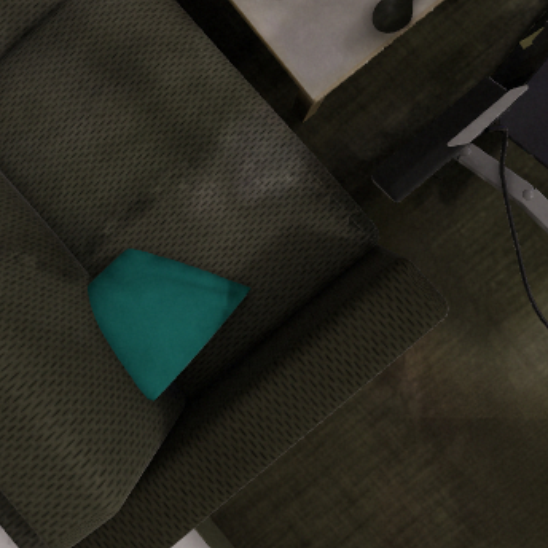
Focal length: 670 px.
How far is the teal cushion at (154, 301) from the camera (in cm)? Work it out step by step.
Real size ~ 23.4 cm
Opposite edges: (111, 262), (203, 347)
Apparent size = sqrt((203 - 111)**2 + (347 - 262)**2) = 125 px
Depth = focal length * real size / apparent size = 670 * 23.4 / 125 = 125.4 cm
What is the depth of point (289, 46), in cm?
129.1
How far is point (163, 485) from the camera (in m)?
1.12
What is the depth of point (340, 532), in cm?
169.9
